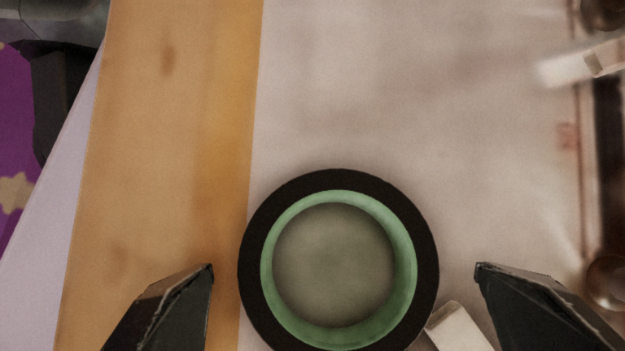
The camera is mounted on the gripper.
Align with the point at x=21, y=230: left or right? Left
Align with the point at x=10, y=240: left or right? Left
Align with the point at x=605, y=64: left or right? Right
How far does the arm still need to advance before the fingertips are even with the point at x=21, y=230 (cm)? 3.6 cm
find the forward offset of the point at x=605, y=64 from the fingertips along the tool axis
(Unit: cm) 2.5 cm
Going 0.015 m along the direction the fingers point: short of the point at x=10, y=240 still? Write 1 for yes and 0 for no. 1
